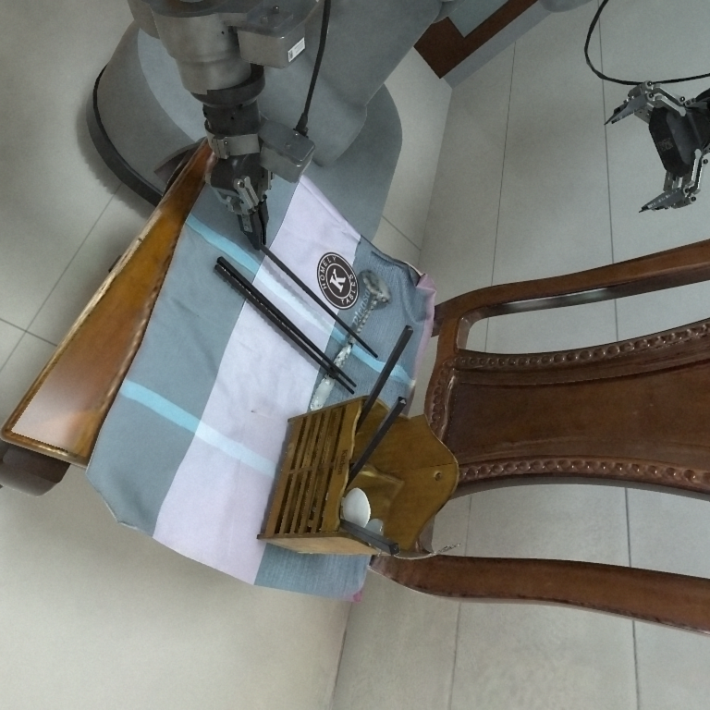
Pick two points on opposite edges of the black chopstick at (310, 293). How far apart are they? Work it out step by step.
True span ≈ 21.1 cm
Edges: (261, 246), (376, 357)
Span in the image = sqrt((376 - 261)^2 + (357 - 246)^2) = 160 px
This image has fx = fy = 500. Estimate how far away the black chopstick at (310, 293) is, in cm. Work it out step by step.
Depth = focal length * true span / span in the image = 500 * 21.1 / 160 = 65.9 cm
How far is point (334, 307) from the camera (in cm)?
69.6
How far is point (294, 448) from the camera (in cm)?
56.0
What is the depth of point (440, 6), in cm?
89.6
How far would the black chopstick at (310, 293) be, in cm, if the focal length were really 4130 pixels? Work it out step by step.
Depth = focal length * true span / span in the image = 4130 * 21.1 / 160 = 544.6 cm
